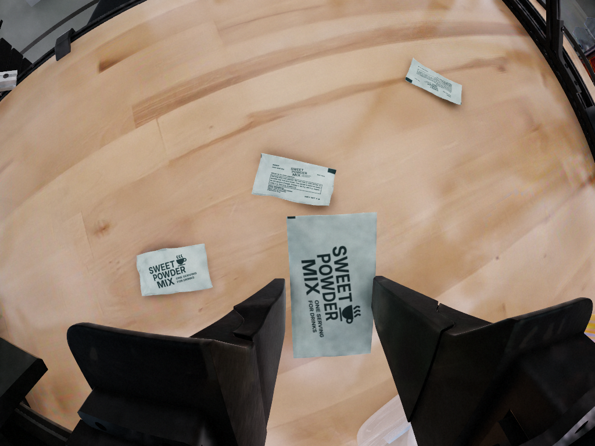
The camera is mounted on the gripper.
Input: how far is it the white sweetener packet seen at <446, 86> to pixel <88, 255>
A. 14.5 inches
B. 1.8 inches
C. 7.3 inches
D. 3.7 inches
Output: A
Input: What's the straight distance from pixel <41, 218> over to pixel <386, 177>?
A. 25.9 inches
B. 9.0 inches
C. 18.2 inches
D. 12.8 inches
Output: D
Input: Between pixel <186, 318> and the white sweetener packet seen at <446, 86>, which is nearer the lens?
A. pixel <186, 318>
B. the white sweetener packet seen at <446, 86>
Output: A
